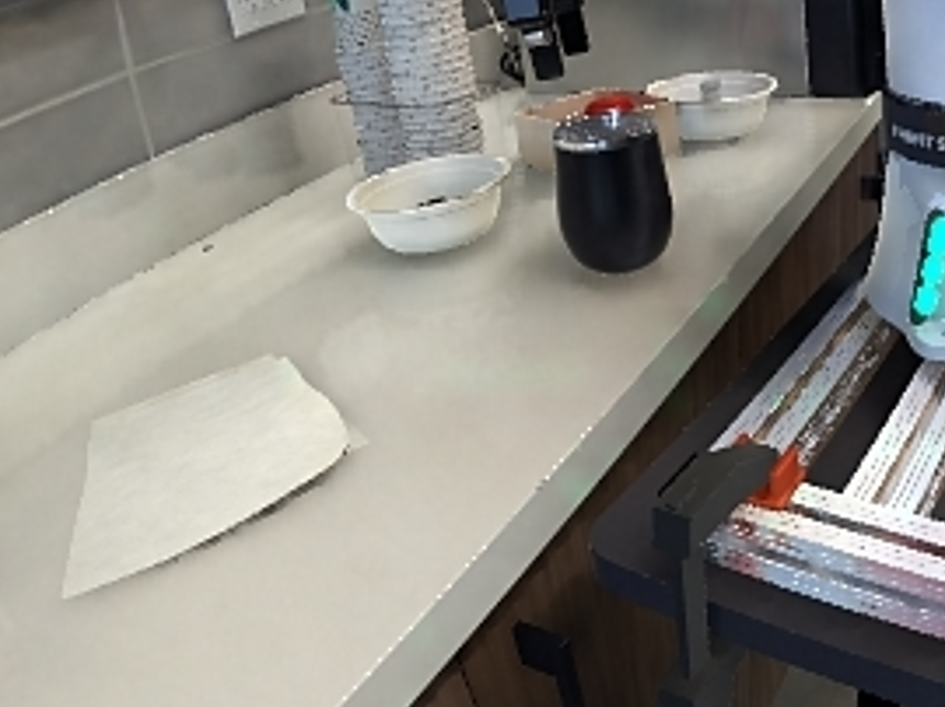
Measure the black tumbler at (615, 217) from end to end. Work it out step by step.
Actual size ≈ 10.5 cm
Edges: (602, 140), (625, 276)
Size in pixels = √((625 − 602)² + (276 − 140)²) = 138 px
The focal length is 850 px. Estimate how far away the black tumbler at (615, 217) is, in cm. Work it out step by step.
Depth = focal length × actual size ÷ size in pixels = 850 × 10.5 ÷ 138 = 64.7 cm
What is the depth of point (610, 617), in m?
0.58
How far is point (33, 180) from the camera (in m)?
0.69
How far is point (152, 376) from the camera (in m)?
0.59
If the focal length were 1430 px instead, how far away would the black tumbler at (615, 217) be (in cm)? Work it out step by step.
Depth = focal length × actual size ÷ size in pixels = 1430 × 10.5 ÷ 138 = 108.8 cm
